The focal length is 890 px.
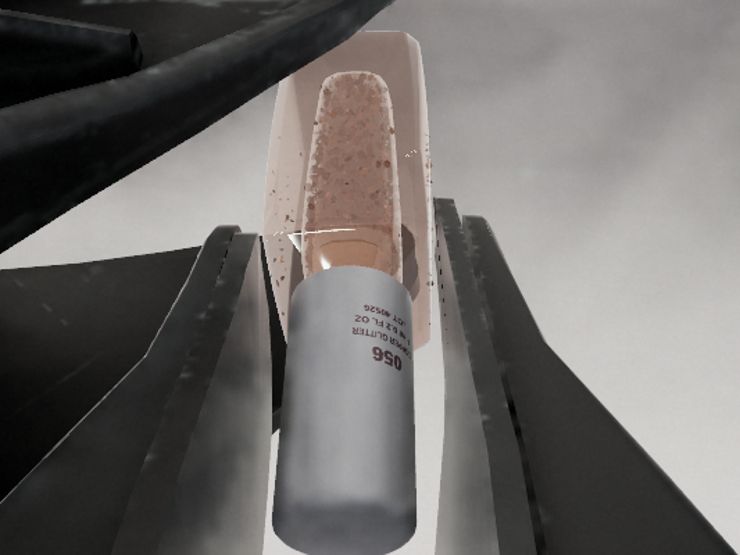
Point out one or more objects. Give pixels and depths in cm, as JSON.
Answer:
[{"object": "small cosmetic container", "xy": [332, 146], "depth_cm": 10.7}, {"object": "cosmetic applicator", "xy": [343, 487], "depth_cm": 8.4}]

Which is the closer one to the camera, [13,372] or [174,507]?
[174,507]

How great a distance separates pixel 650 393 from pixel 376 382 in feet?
0.61

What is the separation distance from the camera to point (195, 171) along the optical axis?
193 millimetres

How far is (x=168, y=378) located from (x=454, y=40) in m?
0.11

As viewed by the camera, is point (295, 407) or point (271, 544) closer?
point (295, 407)

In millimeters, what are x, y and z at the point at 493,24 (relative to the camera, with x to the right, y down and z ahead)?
(23, -47, 164)

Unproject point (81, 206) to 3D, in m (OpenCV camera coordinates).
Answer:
(-0.065, -0.016, 0.202)

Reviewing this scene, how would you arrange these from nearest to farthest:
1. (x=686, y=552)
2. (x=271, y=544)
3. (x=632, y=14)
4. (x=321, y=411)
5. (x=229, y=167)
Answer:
(x=686, y=552), (x=321, y=411), (x=632, y=14), (x=229, y=167), (x=271, y=544)

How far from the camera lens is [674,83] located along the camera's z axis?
0.17 m

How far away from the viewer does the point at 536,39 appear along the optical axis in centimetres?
16.6

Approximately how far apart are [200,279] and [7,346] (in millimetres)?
67

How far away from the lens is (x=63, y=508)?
65mm

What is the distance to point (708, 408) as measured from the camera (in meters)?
0.26

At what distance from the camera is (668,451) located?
283mm

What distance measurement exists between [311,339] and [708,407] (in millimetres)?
200

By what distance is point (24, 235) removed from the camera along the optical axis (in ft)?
0.27

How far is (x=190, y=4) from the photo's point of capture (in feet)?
0.33
